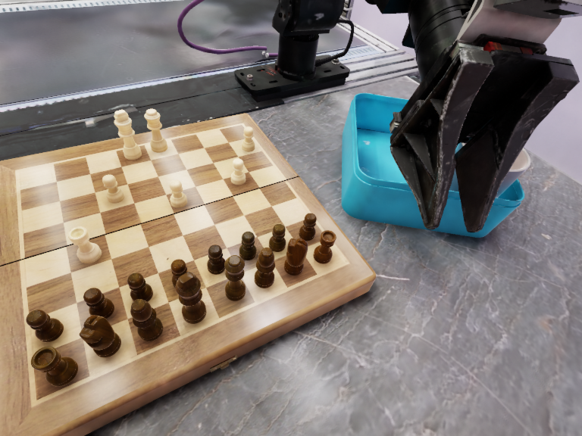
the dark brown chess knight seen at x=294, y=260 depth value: 11 inches.
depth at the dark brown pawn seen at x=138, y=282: 10 inches.
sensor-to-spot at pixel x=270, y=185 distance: 14 inches.
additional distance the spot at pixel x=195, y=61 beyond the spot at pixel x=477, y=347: 11 inches.
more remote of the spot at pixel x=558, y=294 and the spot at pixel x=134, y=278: The spot at pixel x=558, y=294.
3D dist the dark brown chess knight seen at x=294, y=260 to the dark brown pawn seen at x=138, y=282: 5 inches.
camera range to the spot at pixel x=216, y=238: 12 inches.
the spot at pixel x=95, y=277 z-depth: 11 inches.
